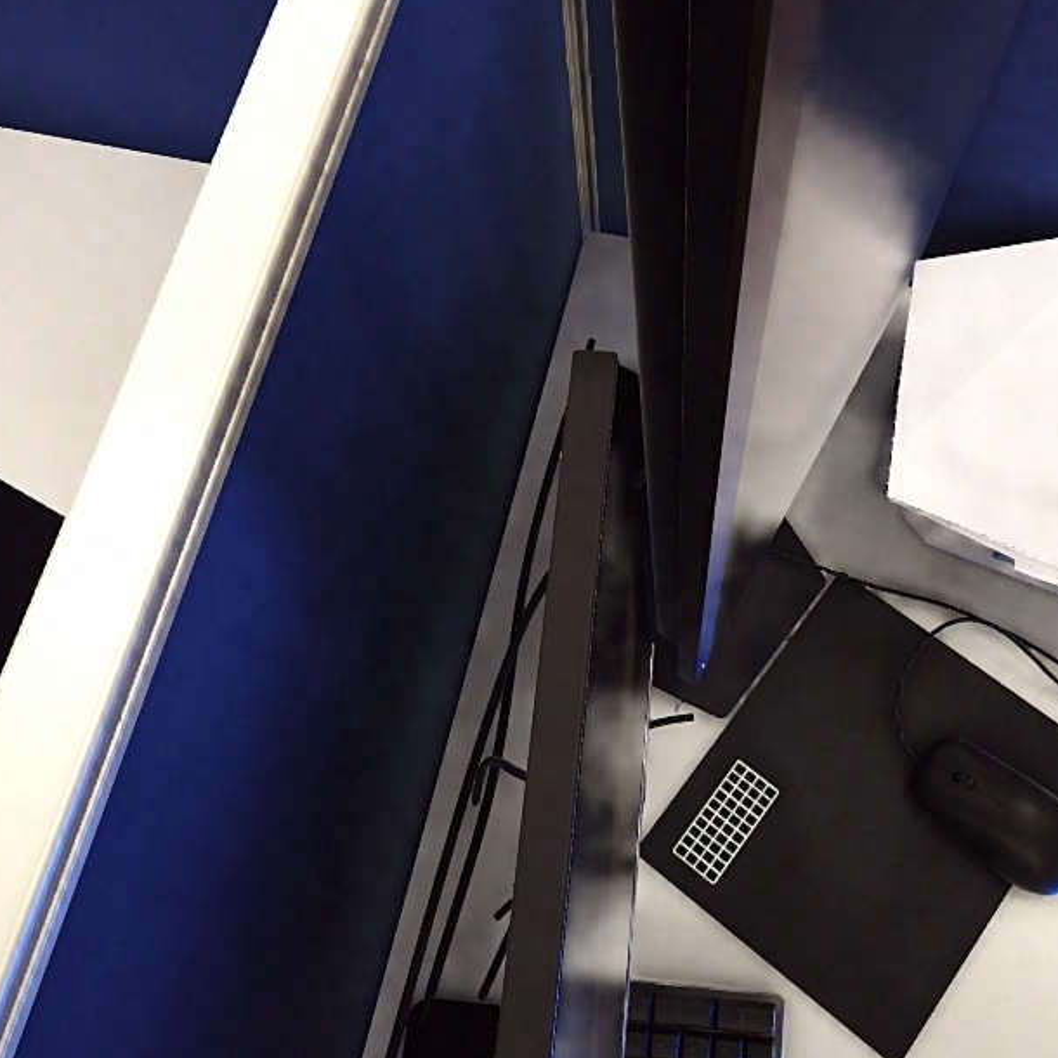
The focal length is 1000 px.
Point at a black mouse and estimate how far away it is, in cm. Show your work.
Location: (1036, 849)
Edge pixels: (971, 851), (1030, 778)
Size in the image = √((1030 - 971)² + (851 - 778)²) = 94 px
Physical size ≈ 6.0 cm
Depth = focal length × physical size / size in the image = 1000 × 6.0 / 94 = 63.8 cm
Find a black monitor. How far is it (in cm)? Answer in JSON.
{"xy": [578, 852], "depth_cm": 21.8}
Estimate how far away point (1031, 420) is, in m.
0.64
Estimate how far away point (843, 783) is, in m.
0.68
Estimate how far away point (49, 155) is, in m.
0.87
